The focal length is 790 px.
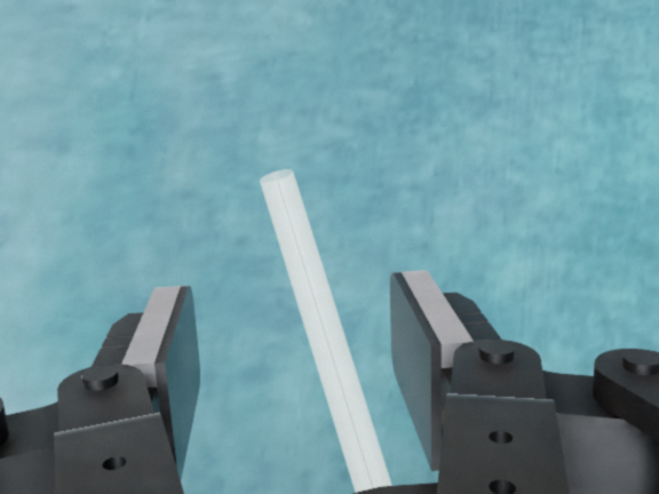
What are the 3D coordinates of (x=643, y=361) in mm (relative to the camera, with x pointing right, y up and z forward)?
(42, -15, 107)

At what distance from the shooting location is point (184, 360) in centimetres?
13.8

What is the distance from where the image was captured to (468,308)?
0.472ft

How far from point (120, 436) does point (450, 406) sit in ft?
0.122

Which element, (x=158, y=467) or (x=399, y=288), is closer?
(x=158, y=467)

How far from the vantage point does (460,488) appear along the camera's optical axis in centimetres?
7.5

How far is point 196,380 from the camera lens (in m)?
0.152

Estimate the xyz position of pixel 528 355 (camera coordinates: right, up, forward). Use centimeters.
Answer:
(2.8, -1.5, 11.3)

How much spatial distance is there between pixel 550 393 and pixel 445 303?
28mm

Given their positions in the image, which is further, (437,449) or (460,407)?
(437,449)

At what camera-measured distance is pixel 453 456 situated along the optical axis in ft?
0.264

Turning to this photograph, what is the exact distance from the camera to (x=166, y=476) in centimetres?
7.9

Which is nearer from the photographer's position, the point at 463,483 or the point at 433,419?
the point at 463,483

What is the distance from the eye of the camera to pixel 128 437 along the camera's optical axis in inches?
3.39

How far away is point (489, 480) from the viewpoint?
0.251 feet
